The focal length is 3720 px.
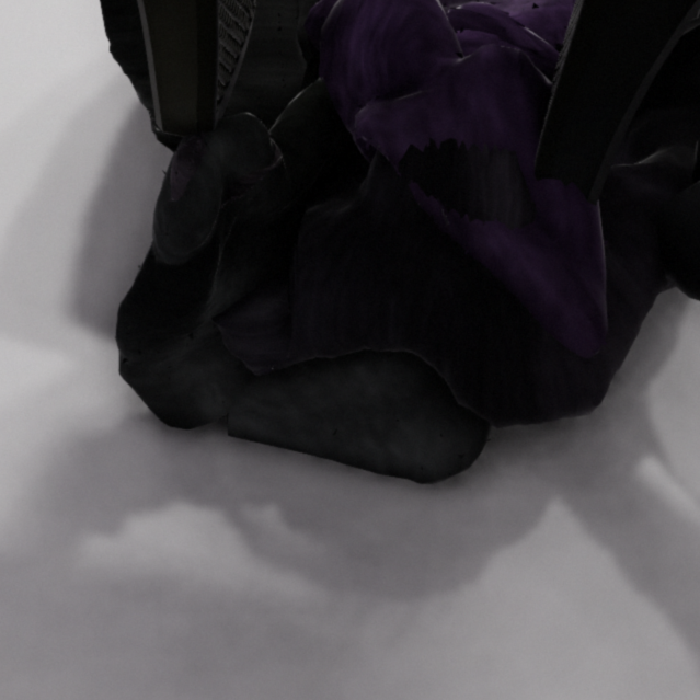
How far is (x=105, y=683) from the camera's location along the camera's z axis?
14.92 inches

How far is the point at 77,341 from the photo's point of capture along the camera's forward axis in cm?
41.3

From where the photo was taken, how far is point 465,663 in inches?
15.16

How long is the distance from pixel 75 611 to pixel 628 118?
76 millimetres

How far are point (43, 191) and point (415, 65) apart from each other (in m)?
0.06

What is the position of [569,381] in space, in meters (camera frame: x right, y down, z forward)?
(0.023, 0.003, 0.395)

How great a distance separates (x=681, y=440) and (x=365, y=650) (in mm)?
48

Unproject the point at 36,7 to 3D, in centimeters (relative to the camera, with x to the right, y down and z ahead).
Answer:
(-3.8, -4.2, 45.3)

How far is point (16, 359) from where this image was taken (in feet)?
1.35

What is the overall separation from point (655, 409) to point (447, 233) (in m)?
0.04

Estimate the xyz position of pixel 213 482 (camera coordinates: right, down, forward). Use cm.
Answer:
(-1.5, 1.4, 40.0)

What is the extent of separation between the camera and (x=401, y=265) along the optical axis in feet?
1.27

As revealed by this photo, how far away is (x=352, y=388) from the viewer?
1.311 ft

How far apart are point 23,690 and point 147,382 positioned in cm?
4.1

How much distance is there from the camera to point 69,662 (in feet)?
1.25

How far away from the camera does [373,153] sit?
0.39 meters

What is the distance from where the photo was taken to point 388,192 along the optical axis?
0.39 meters
